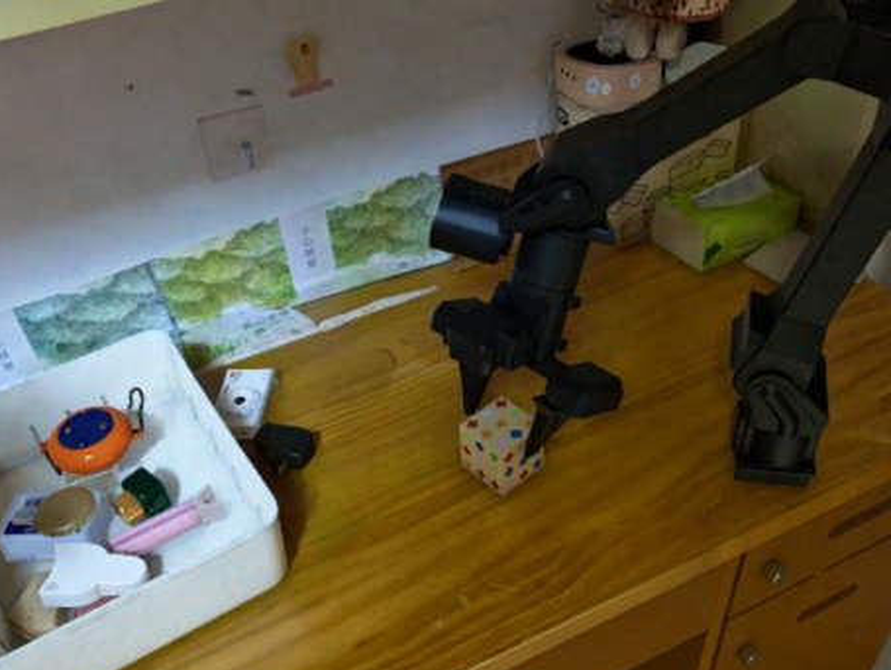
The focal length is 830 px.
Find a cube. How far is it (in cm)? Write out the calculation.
Pixel: (489, 454)
Endpoints: (477, 412), (525, 477)
Size in the image = sqrt((525 - 477)^2 + (477 - 412)^2) = 81 px
Physical size ≈ 7.6 cm
Distance = focal length * physical size / size in the image = 830 * 7.6 / 81 = 77.9 cm
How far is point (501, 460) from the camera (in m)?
0.752
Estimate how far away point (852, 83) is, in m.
0.519
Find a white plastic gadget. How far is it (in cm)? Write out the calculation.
Pixel: (77, 588)
Endpoints: (49, 574), (148, 574)
Size in the image = 148 - 49 = 99 px
Physical size ≈ 8.3 cm
Distance = focal length * physical size / size in the image = 830 * 8.3 / 99 = 69.6 cm
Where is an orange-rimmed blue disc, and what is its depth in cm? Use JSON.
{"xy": [93, 437], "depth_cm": 81.2}
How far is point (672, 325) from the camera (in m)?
0.944
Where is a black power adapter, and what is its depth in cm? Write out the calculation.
Pixel: (287, 450)
Endpoints: (253, 445), (315, 453)
Size in the image = sqrt((315 - 253)^2 + (453 - 445)^2) = 63 px
Physical size ≈ 6.4 cm
Distance = focal length * physical size / size in the image = 830 * 6.4 / 63 = 84.3 cm
